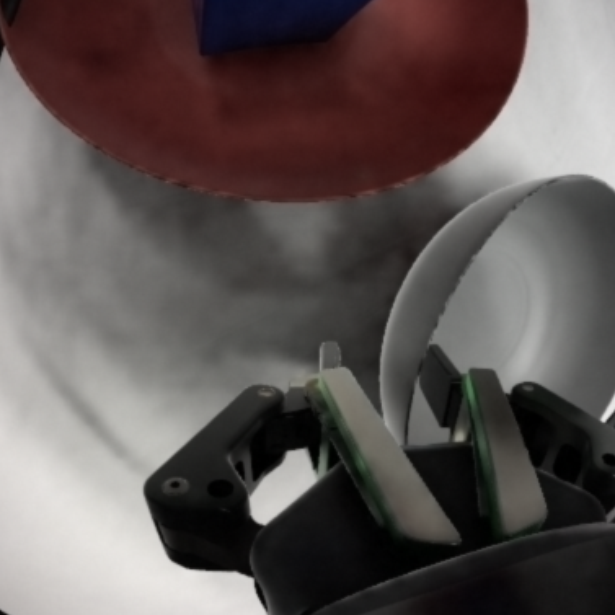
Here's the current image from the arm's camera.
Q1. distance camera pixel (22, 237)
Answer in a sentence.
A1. Along the camera's viewing axis, pixel (22, 237) is 12.6 centimetres out.

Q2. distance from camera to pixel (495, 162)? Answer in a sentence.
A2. Seen from the camera, pixel (495, 162) lies at a depth of 17.9 centimetres.

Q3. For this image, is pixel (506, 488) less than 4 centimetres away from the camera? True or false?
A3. False

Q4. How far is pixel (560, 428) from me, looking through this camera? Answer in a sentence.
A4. Pixel (560, 428) sits 9.8 centimetres from the camera.

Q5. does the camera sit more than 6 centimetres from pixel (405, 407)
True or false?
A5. True

